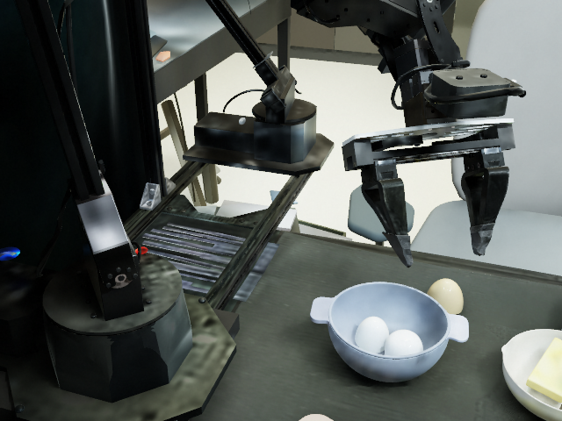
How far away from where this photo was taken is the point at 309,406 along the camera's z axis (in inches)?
24.10

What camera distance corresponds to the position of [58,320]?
544mm

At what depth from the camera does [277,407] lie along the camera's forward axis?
61.1cm

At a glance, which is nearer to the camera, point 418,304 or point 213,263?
point 418,304

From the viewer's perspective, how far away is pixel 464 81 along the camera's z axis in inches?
18.73

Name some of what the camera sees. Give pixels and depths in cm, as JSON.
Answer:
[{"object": "blue-grey container", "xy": [401, 310], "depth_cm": 69.8}]

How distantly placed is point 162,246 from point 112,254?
1.127 feet

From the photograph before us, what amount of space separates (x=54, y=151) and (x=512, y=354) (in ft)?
1.802

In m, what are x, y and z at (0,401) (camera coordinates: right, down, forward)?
(-0.249, 0.169, 0.571)

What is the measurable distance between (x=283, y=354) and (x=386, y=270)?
0.199 metres

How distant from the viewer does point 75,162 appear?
49.3 cm

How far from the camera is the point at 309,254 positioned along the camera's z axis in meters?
0.834

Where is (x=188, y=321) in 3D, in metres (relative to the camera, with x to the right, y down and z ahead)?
(-0.087, 0.104, 0.604)

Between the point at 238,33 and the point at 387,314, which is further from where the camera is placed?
the point at 238,33

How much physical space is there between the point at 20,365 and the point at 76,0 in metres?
0.386

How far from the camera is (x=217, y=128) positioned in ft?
3.414

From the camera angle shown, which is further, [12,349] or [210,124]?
[210,124]

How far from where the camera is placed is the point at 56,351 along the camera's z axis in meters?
0.555
